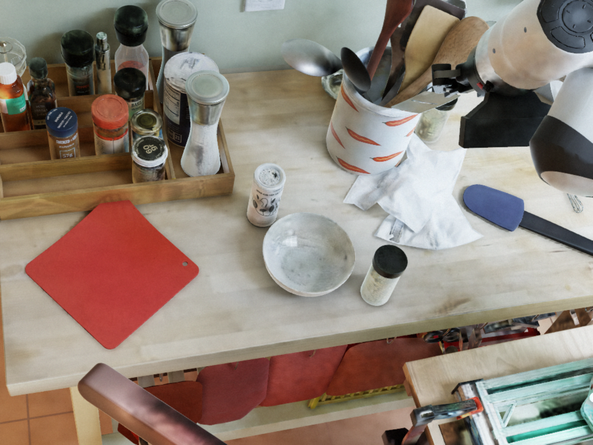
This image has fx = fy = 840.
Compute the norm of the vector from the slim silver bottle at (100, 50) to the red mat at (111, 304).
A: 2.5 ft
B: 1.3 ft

B: 1.3 ft

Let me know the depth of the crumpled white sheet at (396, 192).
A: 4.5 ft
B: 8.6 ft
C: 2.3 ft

A: 4.5 ft

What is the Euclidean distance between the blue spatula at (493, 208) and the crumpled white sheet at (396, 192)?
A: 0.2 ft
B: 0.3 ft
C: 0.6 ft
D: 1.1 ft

C: 0.6 ft

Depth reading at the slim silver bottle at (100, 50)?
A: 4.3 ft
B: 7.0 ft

A: 4.3 ft

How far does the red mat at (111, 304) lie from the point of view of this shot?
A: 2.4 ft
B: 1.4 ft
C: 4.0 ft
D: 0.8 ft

C: 4.0 ft

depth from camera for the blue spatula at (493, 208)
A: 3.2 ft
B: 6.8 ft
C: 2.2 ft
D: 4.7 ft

D: 4.7 ft

